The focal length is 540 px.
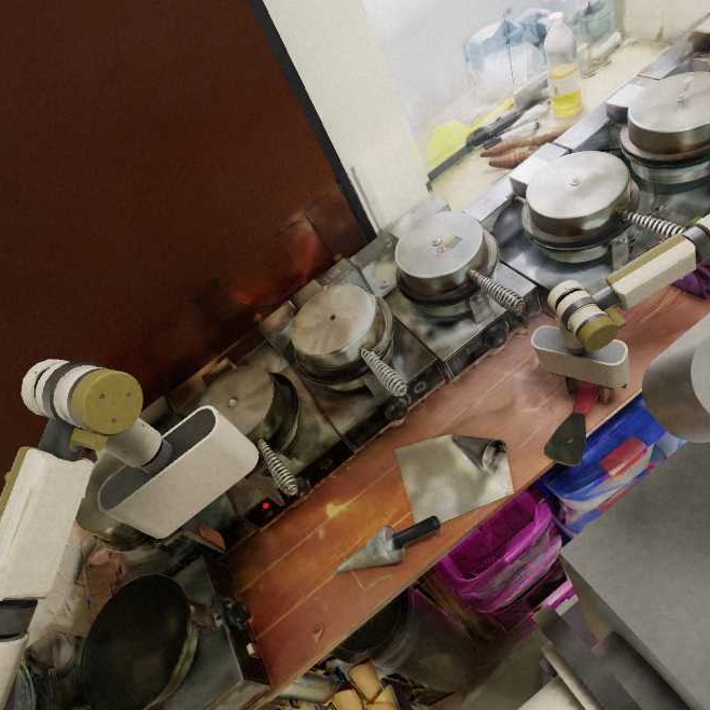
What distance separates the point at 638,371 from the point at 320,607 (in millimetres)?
742

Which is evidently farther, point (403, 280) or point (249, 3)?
point (403, 280)

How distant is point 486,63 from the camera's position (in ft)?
4.718

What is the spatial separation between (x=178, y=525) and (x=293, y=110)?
0.779 meters

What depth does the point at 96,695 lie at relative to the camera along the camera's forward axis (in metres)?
0.860

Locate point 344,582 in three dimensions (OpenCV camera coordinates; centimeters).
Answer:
(-2.0, 42.5, 100.7)

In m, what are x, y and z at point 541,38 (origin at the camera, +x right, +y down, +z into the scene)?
(0.500, -0.850, 1.435)

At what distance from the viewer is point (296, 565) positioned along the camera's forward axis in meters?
1.067

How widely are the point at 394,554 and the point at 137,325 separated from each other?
678 millimetres

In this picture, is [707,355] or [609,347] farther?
[609,347]

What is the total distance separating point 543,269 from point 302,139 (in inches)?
21.90

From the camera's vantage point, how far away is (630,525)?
32.7cm

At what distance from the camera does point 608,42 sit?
1443mm

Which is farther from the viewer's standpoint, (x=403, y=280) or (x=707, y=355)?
(x=403, y=280)

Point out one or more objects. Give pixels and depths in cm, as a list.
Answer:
- spatula [570, 439]: 98.0 cm
- steel waffle iron [446, 309]: 107.1 cm

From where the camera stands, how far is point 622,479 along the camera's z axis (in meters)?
1.225

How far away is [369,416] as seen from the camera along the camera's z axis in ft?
3.571

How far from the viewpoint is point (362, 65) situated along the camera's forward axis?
3.428 ft
